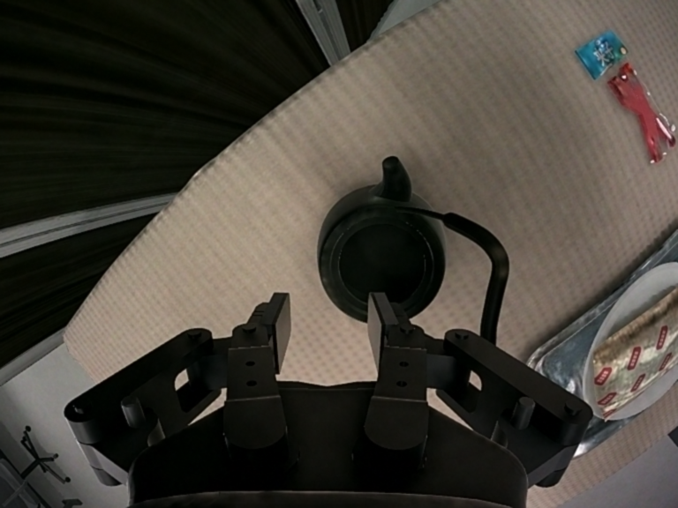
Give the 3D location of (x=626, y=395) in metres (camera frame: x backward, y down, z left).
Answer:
(-0.228, 0.140, -0.284)

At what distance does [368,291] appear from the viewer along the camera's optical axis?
0.271 meters

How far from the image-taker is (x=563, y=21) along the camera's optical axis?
0.195 metres

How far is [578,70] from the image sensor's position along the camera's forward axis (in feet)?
0.672

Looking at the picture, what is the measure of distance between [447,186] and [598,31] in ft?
0.705

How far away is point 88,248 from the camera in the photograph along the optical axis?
0.605 m

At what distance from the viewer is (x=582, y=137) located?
219 mm

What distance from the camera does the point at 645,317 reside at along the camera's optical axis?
0.737 ft

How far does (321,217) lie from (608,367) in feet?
0.973

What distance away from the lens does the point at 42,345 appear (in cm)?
65.6

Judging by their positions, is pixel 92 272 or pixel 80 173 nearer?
pixel 80 173

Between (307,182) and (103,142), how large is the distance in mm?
366

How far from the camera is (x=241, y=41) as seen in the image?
0.409 m

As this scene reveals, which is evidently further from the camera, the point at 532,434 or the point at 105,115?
the point at 105,115

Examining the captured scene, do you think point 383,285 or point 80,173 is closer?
point 383,285

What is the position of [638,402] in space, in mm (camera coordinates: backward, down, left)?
(-252, 170, -342)

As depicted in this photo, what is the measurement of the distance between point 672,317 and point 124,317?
0.574m
